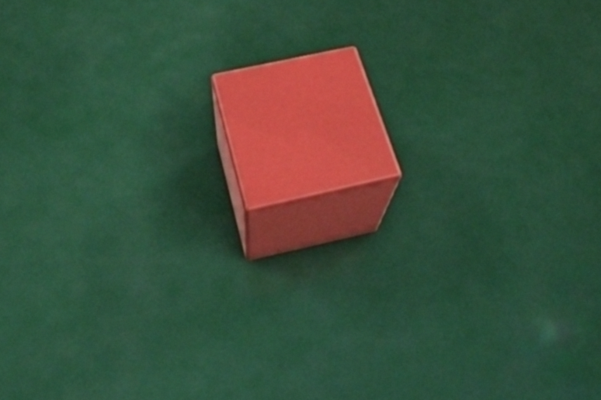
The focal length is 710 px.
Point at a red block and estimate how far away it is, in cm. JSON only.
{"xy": [343, 167], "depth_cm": 15.4}
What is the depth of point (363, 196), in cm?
15.9
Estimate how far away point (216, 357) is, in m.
0.17
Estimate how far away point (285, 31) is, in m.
0.21
